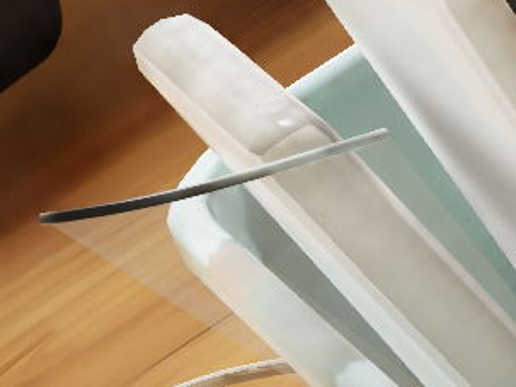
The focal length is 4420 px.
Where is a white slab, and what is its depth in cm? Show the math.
Position in the image: (385, 268)
Endpoints: (257, 357), (391, 141)
Span in the image = sqrt((391 - 257)**2 + (357 - 141)**2) = 254 px
True span ~ 6.5 cm
Depth = focal length * true span / span in the image = 4420 * 6.5 / 254 = 113.1 cm
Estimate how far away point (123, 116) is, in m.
1.969
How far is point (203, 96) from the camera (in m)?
1.169
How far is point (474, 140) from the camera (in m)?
1.162
